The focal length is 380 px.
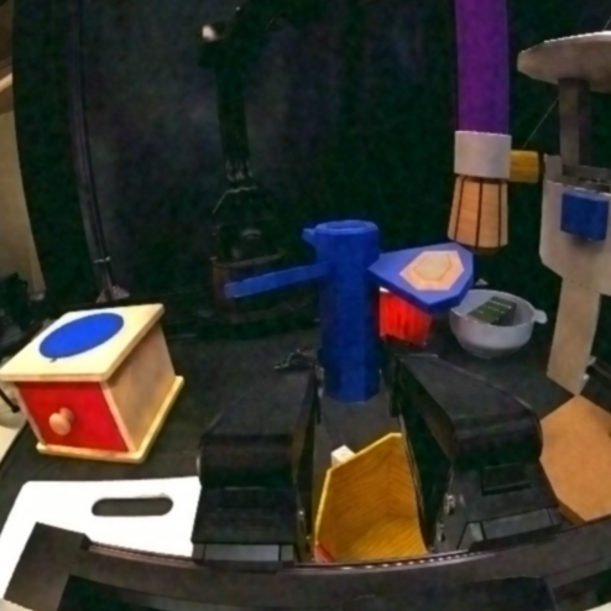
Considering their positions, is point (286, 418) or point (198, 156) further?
point (198, 156)

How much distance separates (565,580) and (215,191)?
0.784 metres

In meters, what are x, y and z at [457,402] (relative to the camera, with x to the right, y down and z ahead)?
(0.033, 0.021, 0.077)

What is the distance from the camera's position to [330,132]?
706 millimetres

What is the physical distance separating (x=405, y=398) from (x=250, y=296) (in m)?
0.477

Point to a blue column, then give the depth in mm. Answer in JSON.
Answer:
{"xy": [348, 276], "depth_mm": 116}

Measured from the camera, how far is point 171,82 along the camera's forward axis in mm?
629

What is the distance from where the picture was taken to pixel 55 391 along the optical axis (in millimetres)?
313

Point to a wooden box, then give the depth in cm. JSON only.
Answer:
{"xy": [79, 391], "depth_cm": 31.1}

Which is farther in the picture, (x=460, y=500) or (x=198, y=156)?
(x=198, y=156)

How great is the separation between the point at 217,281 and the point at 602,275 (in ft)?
1.772

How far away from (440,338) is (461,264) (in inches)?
17.36

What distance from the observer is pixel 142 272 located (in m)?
0.754

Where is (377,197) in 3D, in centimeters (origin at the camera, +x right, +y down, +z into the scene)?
(14.2, -21.7, 73.7)

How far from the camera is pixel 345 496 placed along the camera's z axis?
8.55 inches

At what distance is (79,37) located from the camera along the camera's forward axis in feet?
1.749

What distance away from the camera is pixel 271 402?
9.0 centimetres

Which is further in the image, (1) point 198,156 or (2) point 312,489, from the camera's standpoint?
(1) point 198,156

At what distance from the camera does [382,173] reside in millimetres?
720

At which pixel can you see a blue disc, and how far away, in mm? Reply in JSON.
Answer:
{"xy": [59, 343], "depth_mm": 345}
